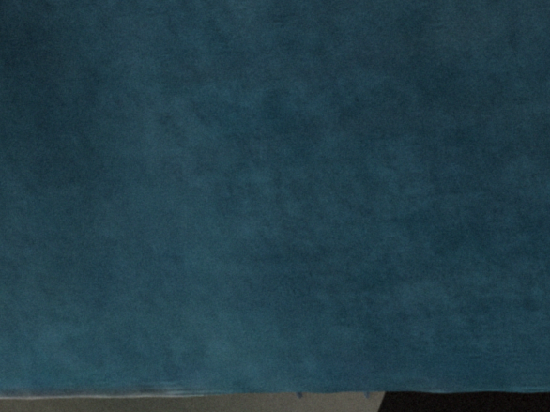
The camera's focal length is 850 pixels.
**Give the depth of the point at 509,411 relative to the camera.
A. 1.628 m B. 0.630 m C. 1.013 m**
B.

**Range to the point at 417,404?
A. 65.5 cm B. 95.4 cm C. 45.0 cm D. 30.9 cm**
A.

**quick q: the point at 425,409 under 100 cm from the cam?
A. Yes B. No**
A.

